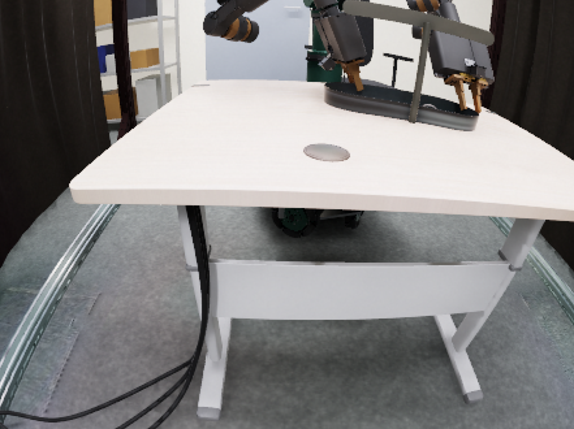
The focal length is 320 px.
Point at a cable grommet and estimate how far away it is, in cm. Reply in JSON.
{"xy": [331, 156], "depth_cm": 30.8}
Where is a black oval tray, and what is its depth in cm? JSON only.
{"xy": [375, 102], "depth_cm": 46.1}
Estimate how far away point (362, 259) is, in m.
1.153
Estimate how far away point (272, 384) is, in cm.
73.4
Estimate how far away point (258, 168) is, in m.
0.283
